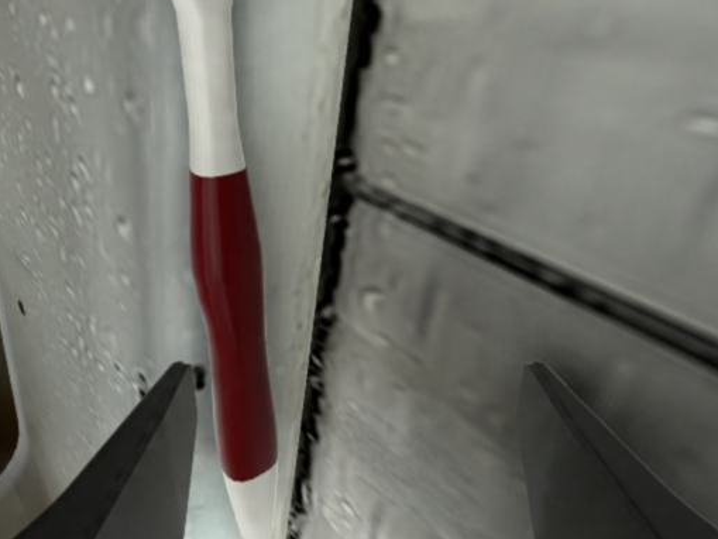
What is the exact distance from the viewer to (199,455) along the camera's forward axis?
122 mm

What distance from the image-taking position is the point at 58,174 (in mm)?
124

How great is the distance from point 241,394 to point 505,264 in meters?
0.061

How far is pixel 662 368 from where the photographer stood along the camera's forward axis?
75 mm

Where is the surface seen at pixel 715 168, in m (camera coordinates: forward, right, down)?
(0.065, 0.045, -0.013)

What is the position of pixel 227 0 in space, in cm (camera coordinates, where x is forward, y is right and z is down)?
(7.2, -1.9, -4.0)

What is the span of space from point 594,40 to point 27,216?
0.169m

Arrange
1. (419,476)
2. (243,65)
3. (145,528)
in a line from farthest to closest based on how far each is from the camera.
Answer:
1. (419,476)
2. (243,65)
3. (145,528)

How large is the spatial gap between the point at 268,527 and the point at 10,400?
8.69 inches

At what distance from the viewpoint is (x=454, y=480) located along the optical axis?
0.112 m

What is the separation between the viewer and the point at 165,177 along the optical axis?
87mm

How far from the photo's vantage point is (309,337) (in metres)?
0.131

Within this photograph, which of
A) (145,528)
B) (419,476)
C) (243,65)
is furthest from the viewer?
(419,476)

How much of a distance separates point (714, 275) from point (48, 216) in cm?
15.6

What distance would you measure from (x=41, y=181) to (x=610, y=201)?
143 millimetres

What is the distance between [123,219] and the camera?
0.098 metres

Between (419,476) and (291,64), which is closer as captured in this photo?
(291,64)

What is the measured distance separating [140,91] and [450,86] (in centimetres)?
5.4

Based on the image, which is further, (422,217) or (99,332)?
(99,332)

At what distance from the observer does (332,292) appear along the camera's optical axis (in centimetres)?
13.1

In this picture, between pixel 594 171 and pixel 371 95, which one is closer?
pixel 594 171

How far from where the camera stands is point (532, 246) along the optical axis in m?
0.086

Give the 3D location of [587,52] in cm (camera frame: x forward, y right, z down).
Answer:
(7.3, 3.3, -3.1)
